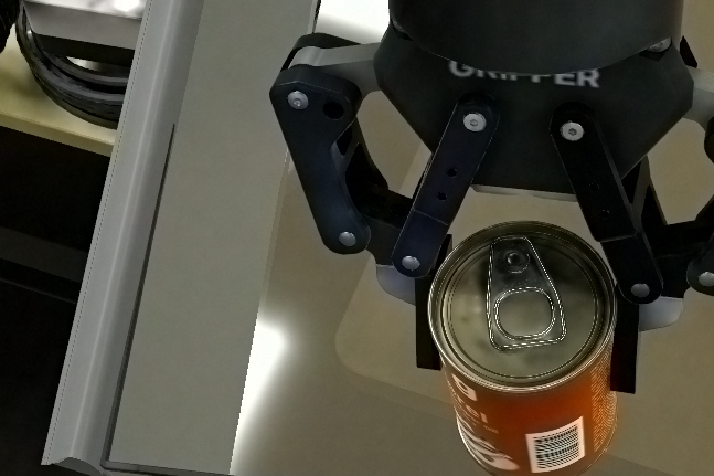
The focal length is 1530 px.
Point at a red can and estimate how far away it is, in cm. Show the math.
Pixel: (485, 318)
Edge pixels: (439, 354), (611, 354)
Apparent size = 611 − 439 = 172 px
Real size ≈ 4.9 cm
Depth = focal length × real size / apparent size = 1530 × 4.9 / 172 = 43.6 cm
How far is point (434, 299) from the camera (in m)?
0.439
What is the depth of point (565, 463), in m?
0.482
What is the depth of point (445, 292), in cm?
44.1
